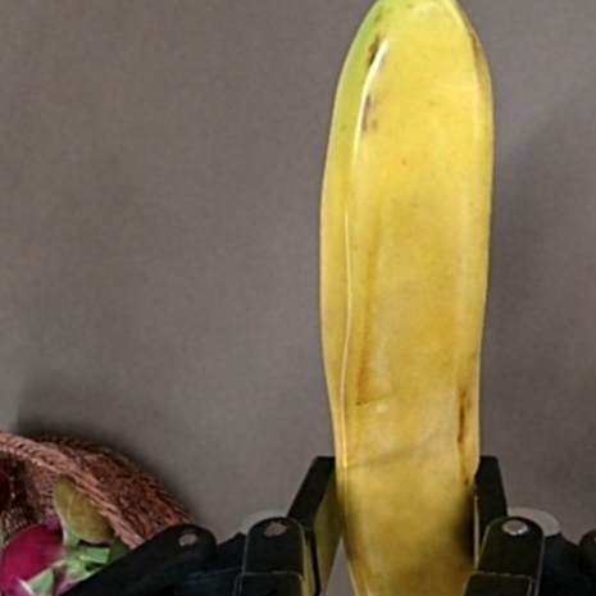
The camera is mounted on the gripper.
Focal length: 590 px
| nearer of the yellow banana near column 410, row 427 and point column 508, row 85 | The yellow banana near column 410, row 427 |
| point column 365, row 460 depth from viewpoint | 0.135 meters |
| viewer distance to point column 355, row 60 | 0.109 meters |
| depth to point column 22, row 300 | 0.487 meters |
